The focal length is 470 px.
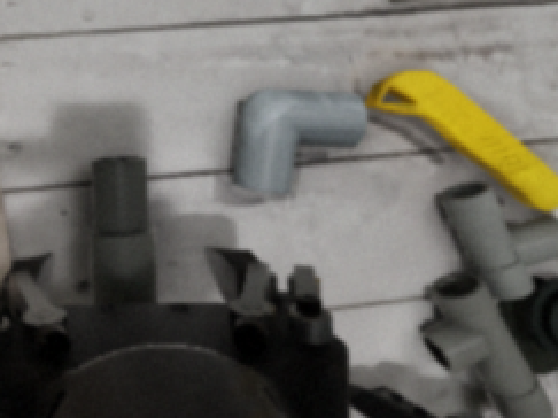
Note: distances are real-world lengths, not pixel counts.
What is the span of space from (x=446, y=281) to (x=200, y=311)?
0.21 metres

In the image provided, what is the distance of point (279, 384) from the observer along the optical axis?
4.46 inches

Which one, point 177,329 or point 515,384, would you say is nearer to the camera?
point 177,329

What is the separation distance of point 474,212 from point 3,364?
0.25 metres

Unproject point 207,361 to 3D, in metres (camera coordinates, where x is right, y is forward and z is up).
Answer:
(-0.015, 0.092, -0.026)

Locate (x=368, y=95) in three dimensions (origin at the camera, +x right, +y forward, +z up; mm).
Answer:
(41, 290, 66)

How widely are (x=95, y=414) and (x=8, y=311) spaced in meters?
0.09

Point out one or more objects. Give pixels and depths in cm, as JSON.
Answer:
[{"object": "gray pvc tee fitting", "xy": [455, 292], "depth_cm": 32.6}, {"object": "gray pipe elbow", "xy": [262, 115], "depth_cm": 24.3}, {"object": "gray pipe fitting", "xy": [120, 214], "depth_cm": 22.3}]

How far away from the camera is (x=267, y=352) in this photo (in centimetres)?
12.4

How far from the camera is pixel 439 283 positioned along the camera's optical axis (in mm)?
322

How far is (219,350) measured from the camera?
12.2cm

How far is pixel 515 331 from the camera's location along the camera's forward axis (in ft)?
1.12

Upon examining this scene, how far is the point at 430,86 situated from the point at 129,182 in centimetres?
16.9

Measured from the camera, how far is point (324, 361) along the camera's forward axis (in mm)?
124

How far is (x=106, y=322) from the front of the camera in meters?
0.13

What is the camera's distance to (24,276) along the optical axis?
134mm

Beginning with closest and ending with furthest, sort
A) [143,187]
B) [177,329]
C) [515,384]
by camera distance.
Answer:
[177,329], [143,187], [515,384]
